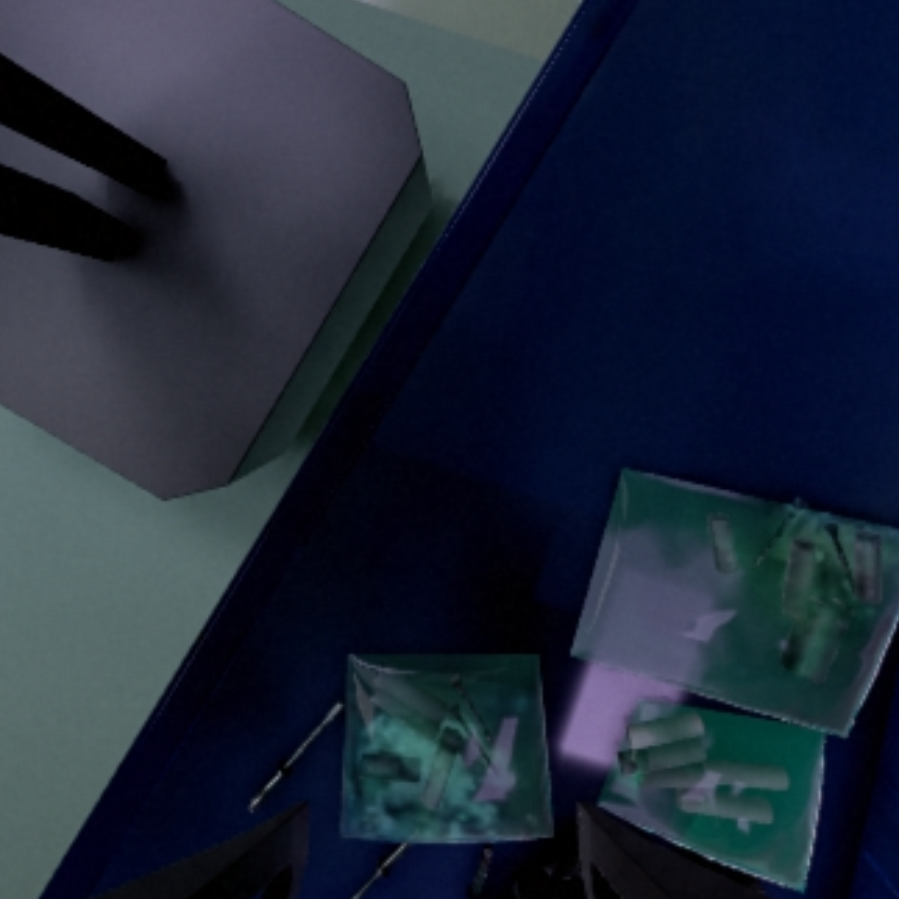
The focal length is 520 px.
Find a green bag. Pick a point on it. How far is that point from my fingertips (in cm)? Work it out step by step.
Where the fingertips would meet: at (443, 824), depth ≈ 14.7 cm
Green bag: at (485, 775), depth ≈ 15.8 cm
Ahead = object depth - fingertip depth = 15.8 - 14.7 = 1.1 cm
Right of the fingertips ≈ 1.2 cm
Down from the fingertips ≈ -0.6 cm
Straight-line distance = √(ahead² + right² + down²) = √(1.1² + 1.2² + (-0.6)²) = 1.7 cm
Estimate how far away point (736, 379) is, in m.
0.16
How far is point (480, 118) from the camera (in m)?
0.87
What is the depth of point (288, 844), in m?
0.13
